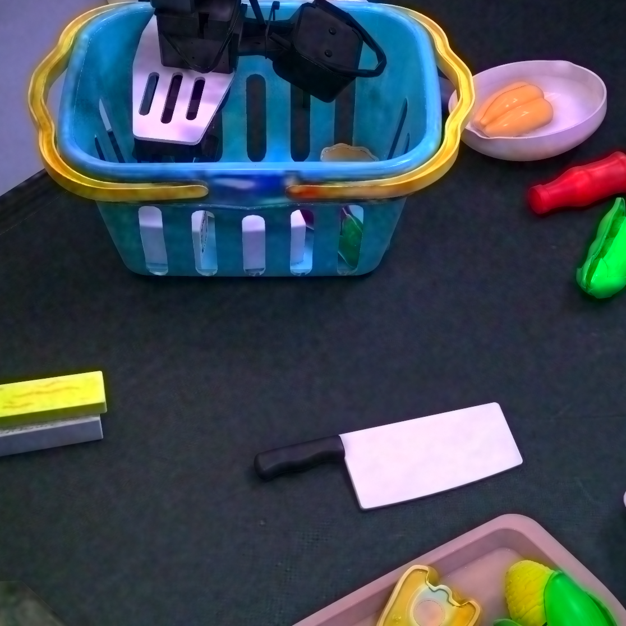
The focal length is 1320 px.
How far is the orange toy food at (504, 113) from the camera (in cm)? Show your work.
Physical size ≈ 5.6 cm
Edges: (475, 126), (544, 98)
Size in the image = sqrt((544 - 475)^2 + (126 - 98)^2) = 74 px
Distance from the camera = focal length * physical size / size in the image = 1320 * 5.6 / 74 = 99.9 cm
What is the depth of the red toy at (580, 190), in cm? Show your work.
Physical size ≈ 2.9 cm
Edges: (573, 167), (586, 205)
Size in the image = sqrt((586 - 573)^2 + (205 - 167)^2) = 40 px
Distance from the camera = focal length * physical size / size in the image = 1320 * 2.9 / 40 = 95.7 cm
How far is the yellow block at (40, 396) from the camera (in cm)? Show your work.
Physical size ≈ 2.7 cm
Edges: (38, 379), (44, 421)
Size in the image = sqrt((44 - 38)^2 + (421 - 379)^2) = 42 px
Distance from the camera = focal length * physical size / size in the image = 1320 * 2.7 / 42 = 84.9 cm
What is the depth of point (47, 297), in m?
0.90
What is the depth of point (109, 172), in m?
0.80
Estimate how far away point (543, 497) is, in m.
0.78
